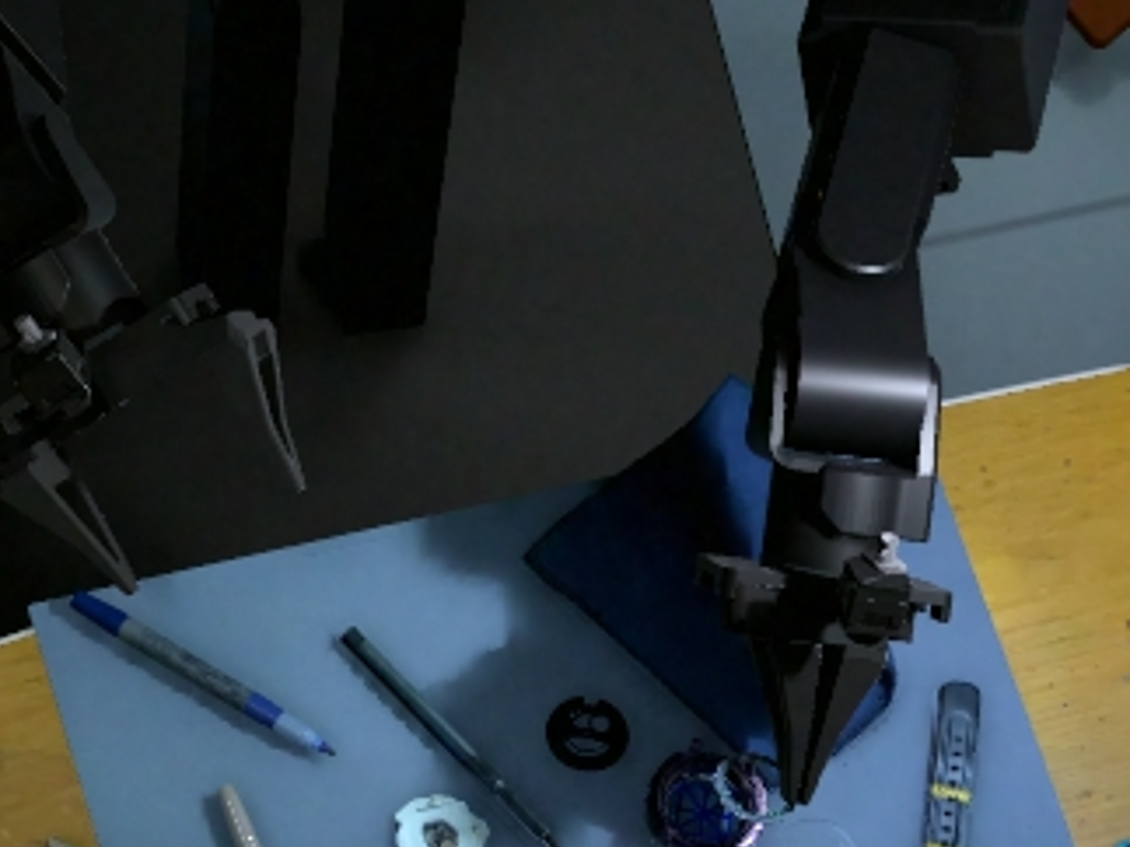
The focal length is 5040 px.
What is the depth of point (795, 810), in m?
2.28
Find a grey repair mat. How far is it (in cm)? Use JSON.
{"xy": [110, 705], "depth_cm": 229.3}
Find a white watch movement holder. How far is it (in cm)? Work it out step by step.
Position in the image: (428, 834)
Edges: (395, 836), (489, 836)
Apparent size = 489 − 395 = 94 px
Real size ≈ 4.2 cm
Depth = focal length × real size ÷ apparent size = 5040 × 4.2 ÷ 94 = 225.2 cm
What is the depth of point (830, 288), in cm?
219.6
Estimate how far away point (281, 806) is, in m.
2.27
